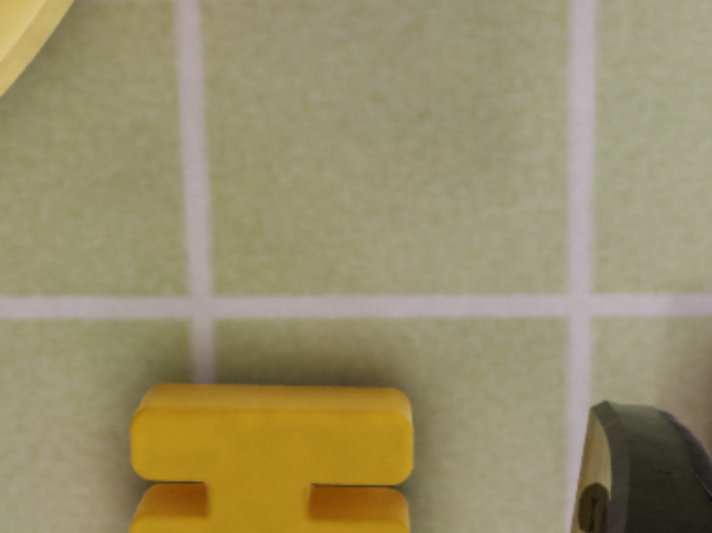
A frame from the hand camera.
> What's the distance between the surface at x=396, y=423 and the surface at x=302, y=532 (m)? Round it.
0.02 meters
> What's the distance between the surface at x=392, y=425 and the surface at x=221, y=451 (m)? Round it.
0.02 meters
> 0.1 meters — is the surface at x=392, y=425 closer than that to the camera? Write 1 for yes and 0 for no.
0
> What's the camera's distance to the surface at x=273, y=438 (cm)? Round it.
16 centimeters
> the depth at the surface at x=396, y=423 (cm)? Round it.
16 centimeters
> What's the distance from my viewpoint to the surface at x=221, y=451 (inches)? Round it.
6 inches
